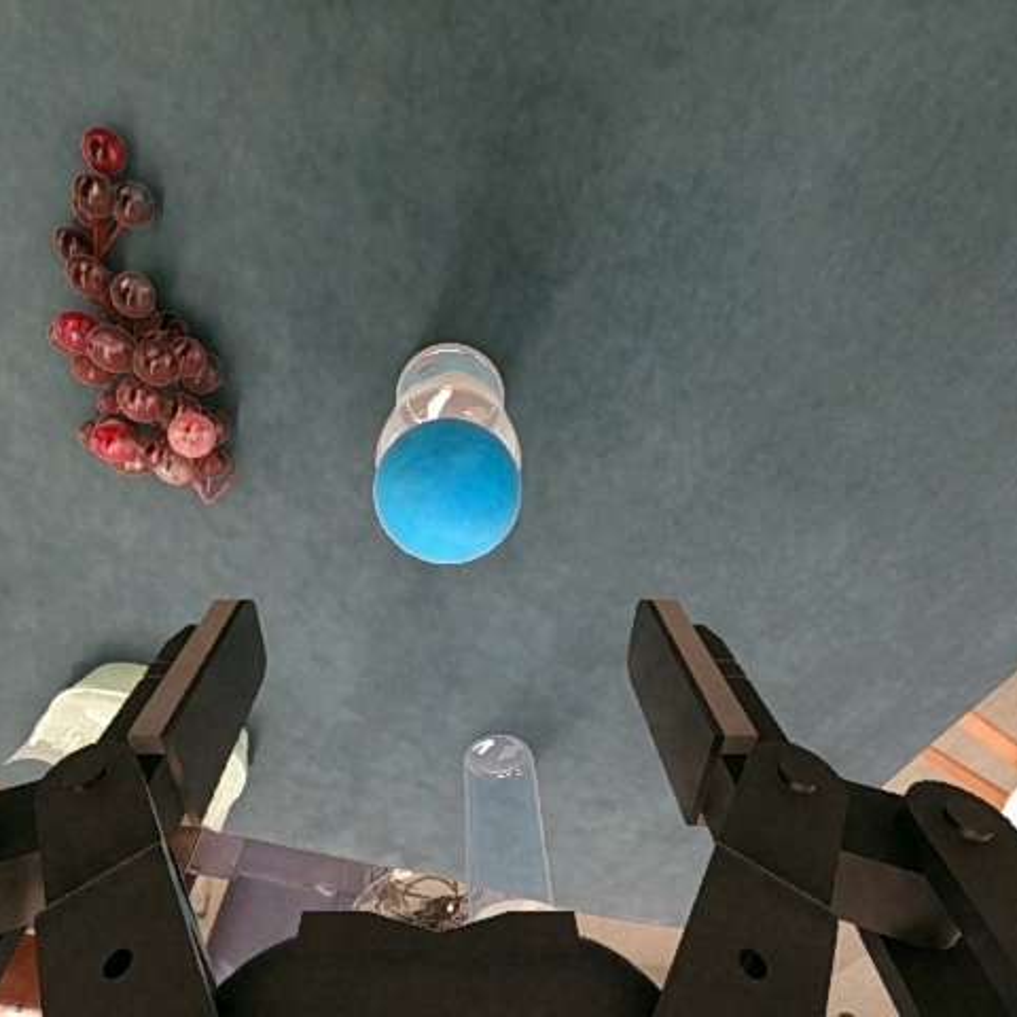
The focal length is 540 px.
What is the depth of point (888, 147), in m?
0.25
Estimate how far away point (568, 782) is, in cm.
45.4
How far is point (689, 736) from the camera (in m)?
0.09
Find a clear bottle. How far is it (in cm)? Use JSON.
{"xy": [520, 873], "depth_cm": 33.3}
